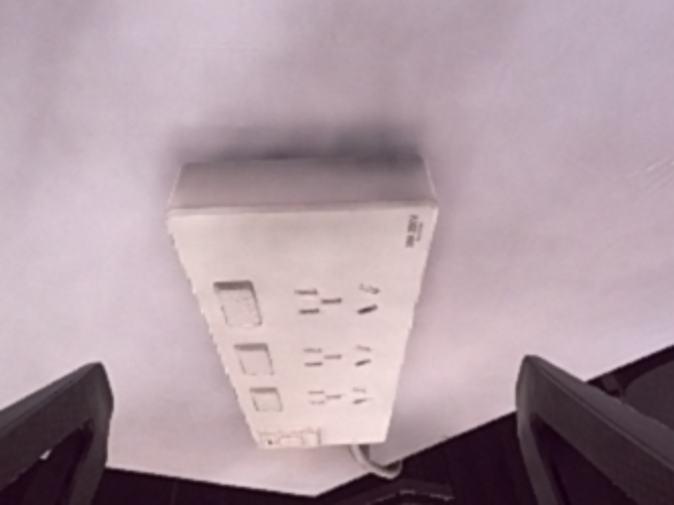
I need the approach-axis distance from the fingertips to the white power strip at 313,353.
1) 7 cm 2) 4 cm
1
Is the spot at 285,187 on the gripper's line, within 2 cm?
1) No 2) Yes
1
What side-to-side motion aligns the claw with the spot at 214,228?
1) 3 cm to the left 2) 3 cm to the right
1
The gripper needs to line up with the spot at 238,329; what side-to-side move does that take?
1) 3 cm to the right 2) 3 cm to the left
2
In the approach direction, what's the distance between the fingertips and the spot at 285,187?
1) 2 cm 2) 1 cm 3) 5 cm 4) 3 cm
3
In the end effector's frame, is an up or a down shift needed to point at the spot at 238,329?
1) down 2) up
1
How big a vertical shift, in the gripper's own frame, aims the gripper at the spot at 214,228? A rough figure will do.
2 cm up
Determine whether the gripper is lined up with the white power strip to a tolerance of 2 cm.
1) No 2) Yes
1
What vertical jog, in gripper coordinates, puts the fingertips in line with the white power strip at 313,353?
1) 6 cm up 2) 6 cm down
2
